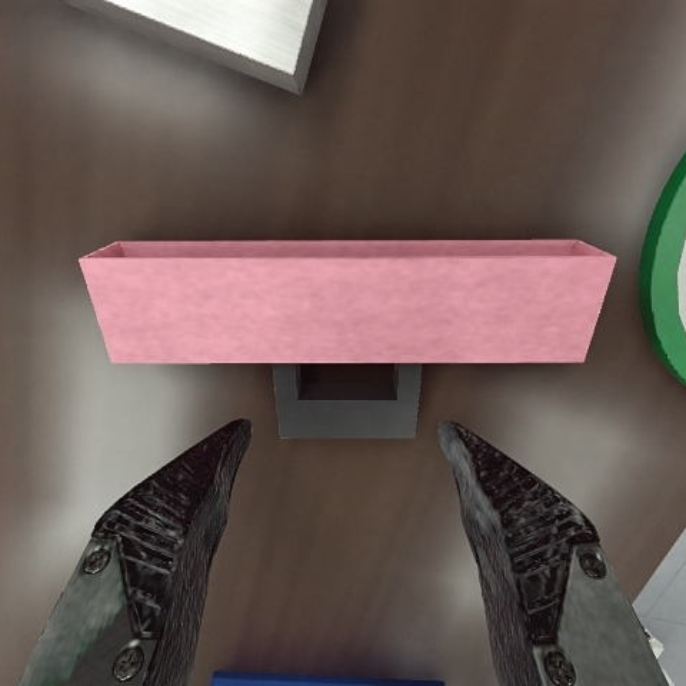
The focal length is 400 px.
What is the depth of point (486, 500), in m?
0.105
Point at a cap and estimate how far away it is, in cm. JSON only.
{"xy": [332, 296], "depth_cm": 12.0}
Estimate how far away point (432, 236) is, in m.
0.139
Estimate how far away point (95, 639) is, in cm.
7.9
